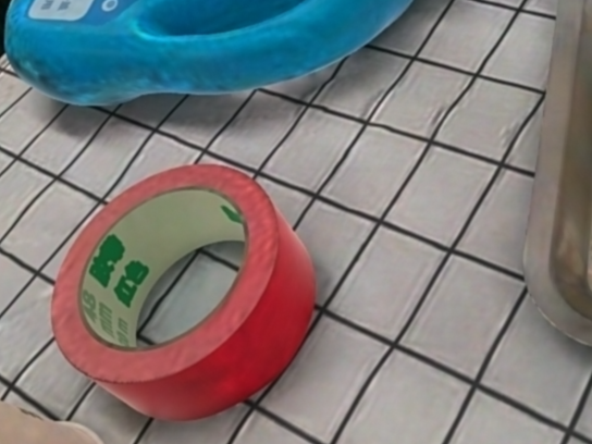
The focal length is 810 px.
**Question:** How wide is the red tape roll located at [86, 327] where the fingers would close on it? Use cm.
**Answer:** 9.5

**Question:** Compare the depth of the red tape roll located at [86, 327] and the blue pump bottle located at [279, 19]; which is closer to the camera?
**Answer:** red tape roll

